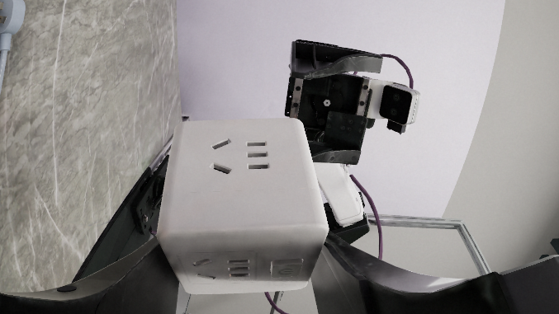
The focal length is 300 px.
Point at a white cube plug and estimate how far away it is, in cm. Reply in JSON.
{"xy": [273, 218], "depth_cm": 9.9}
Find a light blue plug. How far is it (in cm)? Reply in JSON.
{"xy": [7, 16], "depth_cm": 16.2}
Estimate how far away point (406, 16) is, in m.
0.63
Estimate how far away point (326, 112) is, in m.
0.35
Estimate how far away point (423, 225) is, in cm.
96.1
